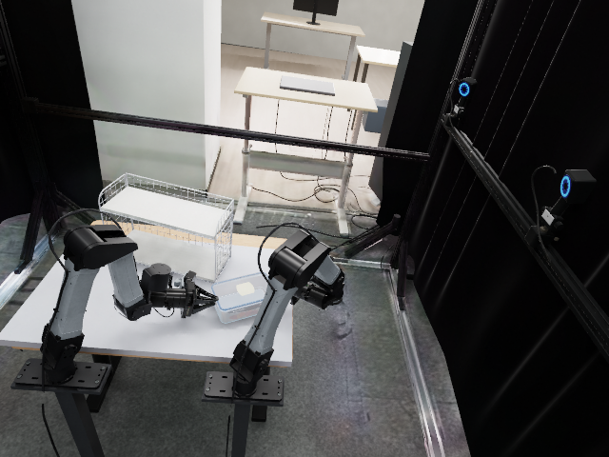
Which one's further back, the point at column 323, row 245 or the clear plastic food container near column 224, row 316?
the clear plastic food container near column 224, row 316
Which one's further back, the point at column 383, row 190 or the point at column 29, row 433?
the point at column 383, row 190
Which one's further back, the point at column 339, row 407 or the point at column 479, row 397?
the point at column 339, row 407
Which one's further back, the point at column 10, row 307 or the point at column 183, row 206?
the point at column 10, row 307
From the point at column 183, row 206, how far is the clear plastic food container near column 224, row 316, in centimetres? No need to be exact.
41 cm
